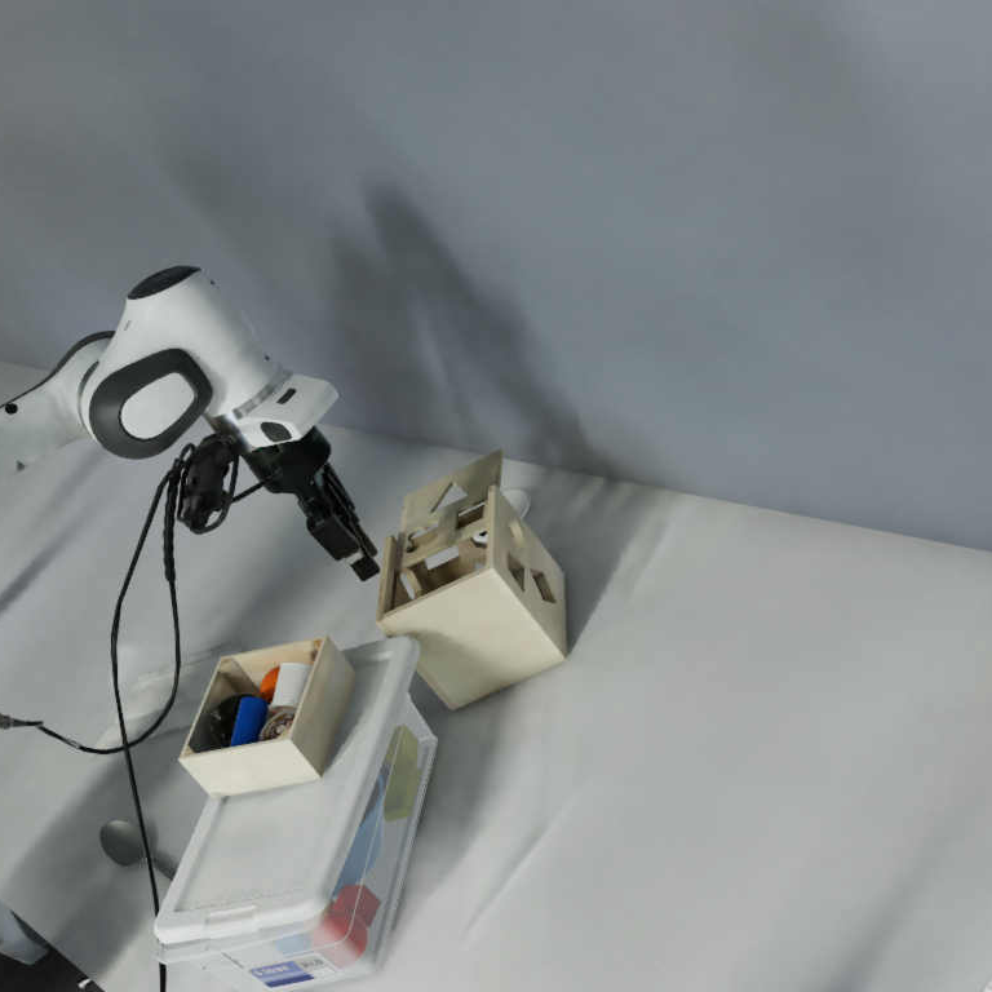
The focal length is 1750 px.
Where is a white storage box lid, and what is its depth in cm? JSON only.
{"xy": [300, 832], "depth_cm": 161.6}
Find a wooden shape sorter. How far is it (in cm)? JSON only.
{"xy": [522, 620], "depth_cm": 175.4}
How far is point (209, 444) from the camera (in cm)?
169.9
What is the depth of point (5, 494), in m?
2.972
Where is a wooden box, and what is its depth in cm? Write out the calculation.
Position in the image: (244, 773)
Opposite edges: (188, 735), (348, 701)
Span in the image = √((348 − 188)² + (735 − 701)²) = 164 px
Actual span ≈ 15.8 cm
Distance = focal length × actual span ÷ span in the image = 1750 × 15.8 ÷ 164 = 168.6 cm
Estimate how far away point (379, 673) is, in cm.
173.6
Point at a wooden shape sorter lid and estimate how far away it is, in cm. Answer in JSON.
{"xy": [447, 530], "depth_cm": 183.5}
